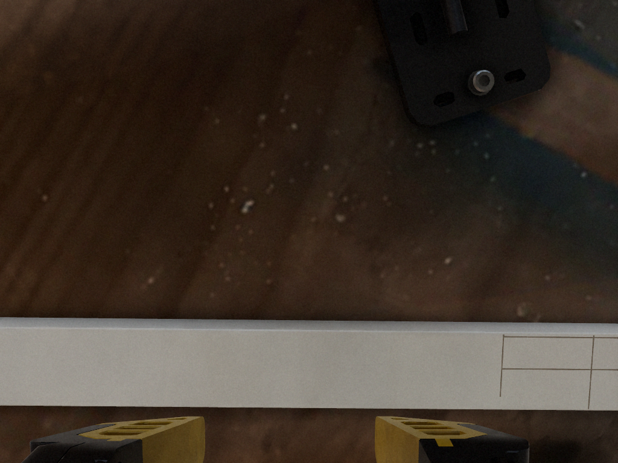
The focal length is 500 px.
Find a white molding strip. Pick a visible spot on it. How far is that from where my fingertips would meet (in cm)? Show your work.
Where the fingertips would meet: at (290, 434), depth ≈ 17.8 cm
White molding strip: at (563, 349), depth ≈ 24.8 cm
Ahead = object depth - fingertip depth = 24.8 - 17.8 = 7.0 cm
Right of the fingertips ≈ 13.3 cm
Down from the fingertips ≈ -1.4 cm
Distance = sqrt(ahead^2 + right^2 + down^2) = sqrt(7.0^2 + 13.3^2 + (-1.4)^2) = 15.1 cm
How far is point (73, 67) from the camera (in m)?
0.248
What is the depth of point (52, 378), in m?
0.246
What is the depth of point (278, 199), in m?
0.256
